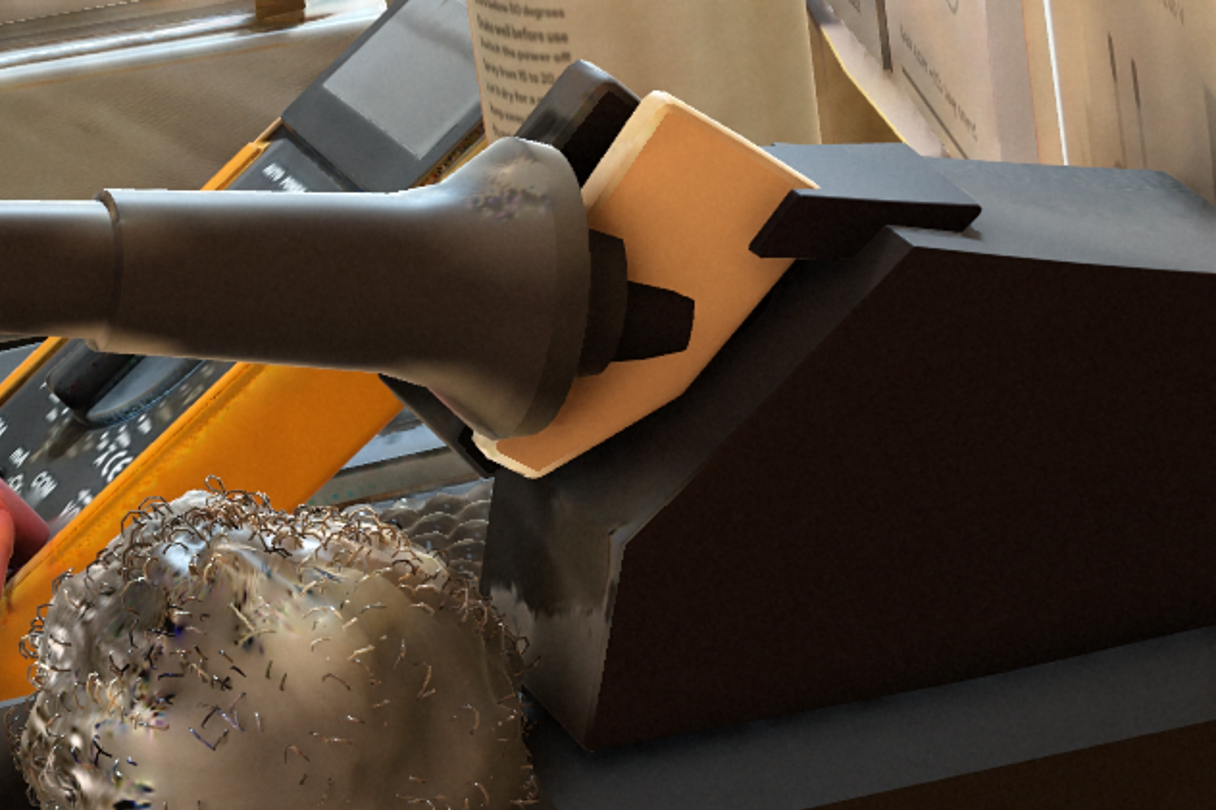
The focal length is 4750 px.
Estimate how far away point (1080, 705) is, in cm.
51.1
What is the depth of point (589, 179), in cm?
50.6
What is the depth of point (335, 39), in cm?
96.7
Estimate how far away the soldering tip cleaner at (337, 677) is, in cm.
52.5
